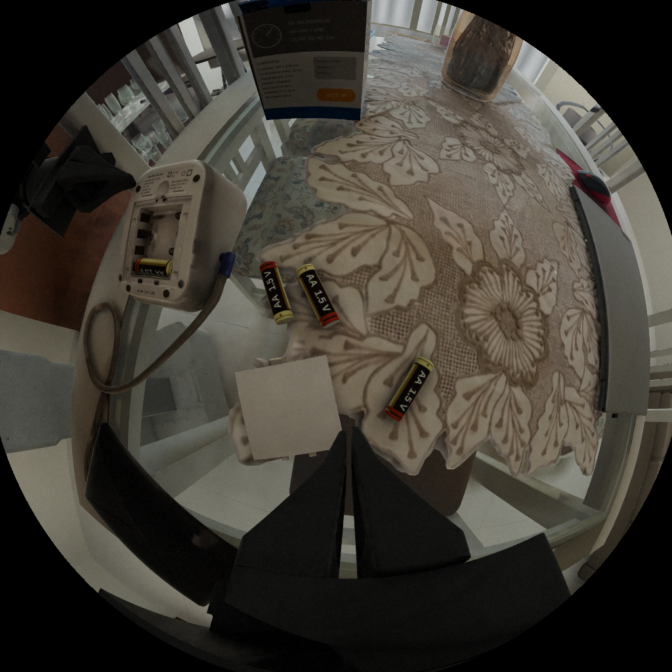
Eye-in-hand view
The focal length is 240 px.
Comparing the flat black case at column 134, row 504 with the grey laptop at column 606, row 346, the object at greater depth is the grey laptop.
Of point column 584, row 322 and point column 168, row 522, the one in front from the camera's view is point column 168, row 522.
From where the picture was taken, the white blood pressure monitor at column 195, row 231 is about 14 centimetres away.
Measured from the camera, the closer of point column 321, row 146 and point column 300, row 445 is point column 300, row 445.
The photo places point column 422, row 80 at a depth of 26 centimetres.
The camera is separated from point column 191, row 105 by 22 centimetres.
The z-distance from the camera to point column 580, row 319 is 19 centimetres.
